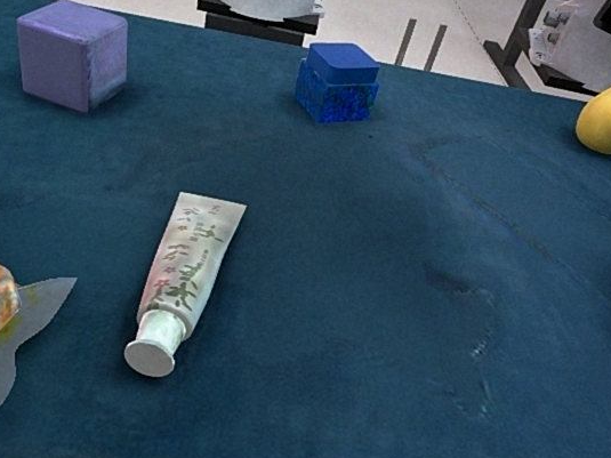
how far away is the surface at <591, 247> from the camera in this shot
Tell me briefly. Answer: Looks like 52.6 cm.
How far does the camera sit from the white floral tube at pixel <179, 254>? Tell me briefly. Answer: About 37.0 cm.
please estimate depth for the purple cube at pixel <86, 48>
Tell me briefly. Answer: 47.1 cm, roughly.
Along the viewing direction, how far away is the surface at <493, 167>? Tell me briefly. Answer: 60.2 cm from the camera.
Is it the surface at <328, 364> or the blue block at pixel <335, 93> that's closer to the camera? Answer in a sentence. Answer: I'd say the surface at <328, 364>.
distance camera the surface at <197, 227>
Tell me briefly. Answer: Around 40.5 cm.
